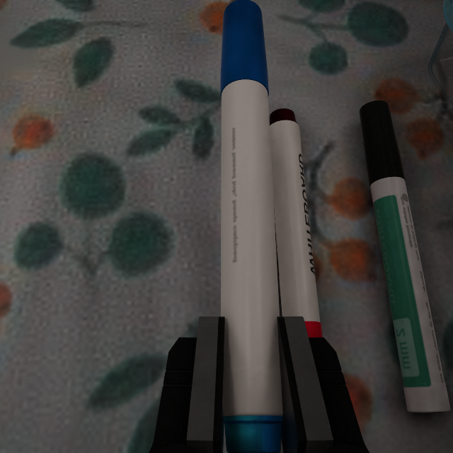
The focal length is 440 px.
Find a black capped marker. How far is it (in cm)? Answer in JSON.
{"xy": [403, 295], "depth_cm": 18.7}
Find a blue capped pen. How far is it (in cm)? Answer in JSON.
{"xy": [254, 260], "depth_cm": 11.7}
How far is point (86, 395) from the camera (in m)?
0.185
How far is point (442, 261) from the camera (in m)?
0.208
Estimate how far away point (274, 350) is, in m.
0.109
